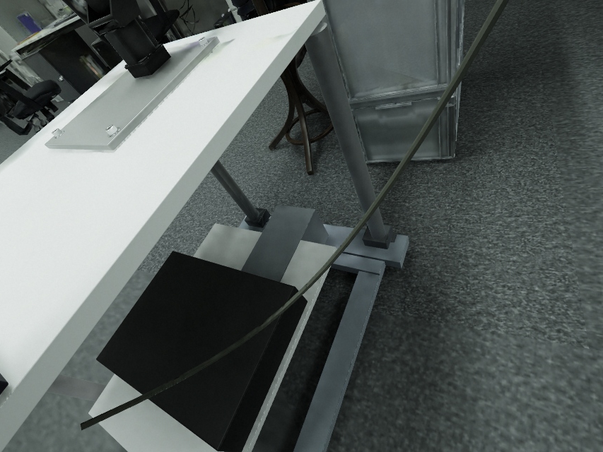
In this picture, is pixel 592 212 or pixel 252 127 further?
pixel 252 127

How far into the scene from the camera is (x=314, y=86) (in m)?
1.94

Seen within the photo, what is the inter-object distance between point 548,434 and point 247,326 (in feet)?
2.27

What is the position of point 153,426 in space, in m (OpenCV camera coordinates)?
(-0.366, 0.495, 0.755)

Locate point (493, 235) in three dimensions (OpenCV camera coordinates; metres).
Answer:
(0.597, 0.030, 0.952)

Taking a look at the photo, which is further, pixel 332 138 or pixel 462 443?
pixel 332 138

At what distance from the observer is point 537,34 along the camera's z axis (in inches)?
56.72

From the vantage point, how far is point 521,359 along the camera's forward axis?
2.443 feet

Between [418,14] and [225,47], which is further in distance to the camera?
[418,14]

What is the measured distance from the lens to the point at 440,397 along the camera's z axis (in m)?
0.76

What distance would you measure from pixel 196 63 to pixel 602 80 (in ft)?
4.84

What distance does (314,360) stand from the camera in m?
0.93

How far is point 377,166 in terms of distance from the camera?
1.32m

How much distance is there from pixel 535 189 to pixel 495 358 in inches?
22.54

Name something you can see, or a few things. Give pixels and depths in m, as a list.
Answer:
- brown coat rack [295,82]: 1.349 m

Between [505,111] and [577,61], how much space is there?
14.76 inches

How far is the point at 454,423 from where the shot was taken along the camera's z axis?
28.37 inches

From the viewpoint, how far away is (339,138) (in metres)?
0.68
